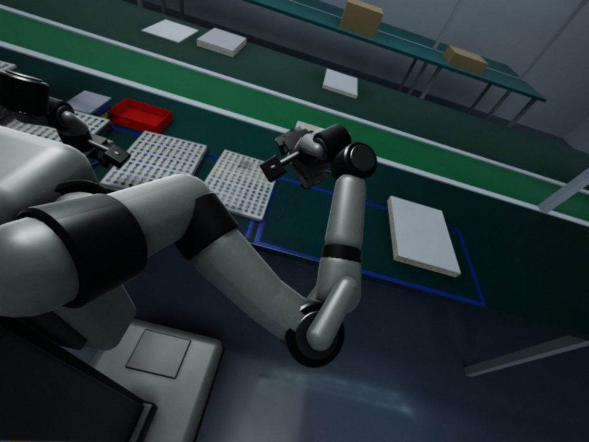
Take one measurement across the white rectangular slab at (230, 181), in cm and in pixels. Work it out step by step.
Real size ≈ 23.9 cm
Endpoints: (208, 174), (270, 194)
Size in the image = √((270 - 208)² + (194 - 174)²) = 65 px
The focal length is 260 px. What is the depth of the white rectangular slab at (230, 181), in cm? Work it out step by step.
Distance = focal length × real size / size in the image = 260 × 23.9 / 65 = 95.6 cm
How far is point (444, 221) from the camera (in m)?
1.077
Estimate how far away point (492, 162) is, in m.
1.604
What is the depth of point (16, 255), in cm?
18.8
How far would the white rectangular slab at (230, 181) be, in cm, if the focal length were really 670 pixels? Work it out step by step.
Distance = focal length × real size / size in the image = 670 × 23.9 / 65 = 246.4 cm
